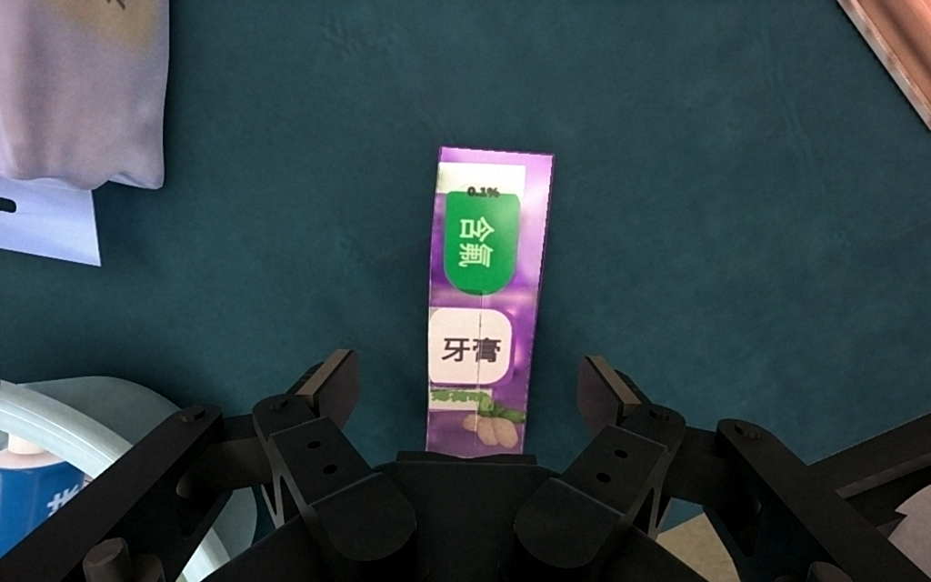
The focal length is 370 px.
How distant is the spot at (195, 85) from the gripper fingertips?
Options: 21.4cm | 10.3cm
21.4cm
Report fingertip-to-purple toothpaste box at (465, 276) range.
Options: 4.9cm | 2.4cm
4.9cm
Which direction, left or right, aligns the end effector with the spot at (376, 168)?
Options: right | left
left
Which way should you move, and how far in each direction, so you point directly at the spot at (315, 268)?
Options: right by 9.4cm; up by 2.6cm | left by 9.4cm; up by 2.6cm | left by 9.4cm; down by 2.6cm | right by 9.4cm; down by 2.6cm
left by 9.4cm; up by 2.6cm
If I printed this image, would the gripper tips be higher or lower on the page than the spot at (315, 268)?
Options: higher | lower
lower
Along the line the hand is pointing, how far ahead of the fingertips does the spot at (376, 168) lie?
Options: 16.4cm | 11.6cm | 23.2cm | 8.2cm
8.2cm
